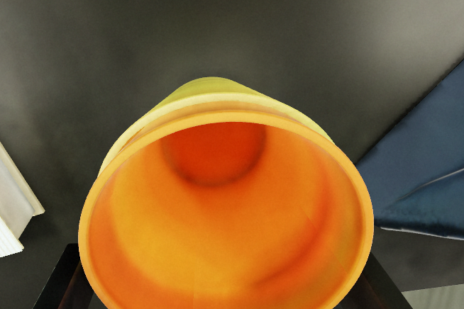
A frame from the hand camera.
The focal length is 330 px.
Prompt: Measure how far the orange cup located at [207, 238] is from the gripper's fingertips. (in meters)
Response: 0.011 m.

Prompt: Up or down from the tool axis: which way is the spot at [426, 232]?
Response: Move the gripper down.

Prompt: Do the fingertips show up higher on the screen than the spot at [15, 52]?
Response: No.

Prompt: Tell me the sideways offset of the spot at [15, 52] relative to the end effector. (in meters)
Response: Should be 0.096 m to the left.

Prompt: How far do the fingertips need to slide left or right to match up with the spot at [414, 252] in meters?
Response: Looks like 0.136 m to the right.

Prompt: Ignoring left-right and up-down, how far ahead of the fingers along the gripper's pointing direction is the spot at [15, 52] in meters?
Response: I'd say 0.067 m.

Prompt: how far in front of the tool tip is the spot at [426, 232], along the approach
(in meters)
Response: 0.065 m or so.

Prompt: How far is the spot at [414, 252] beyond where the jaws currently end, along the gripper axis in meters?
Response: 0.067 m more.

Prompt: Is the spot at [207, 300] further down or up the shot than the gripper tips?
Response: The spot at [207, 300] is further down in the shot.

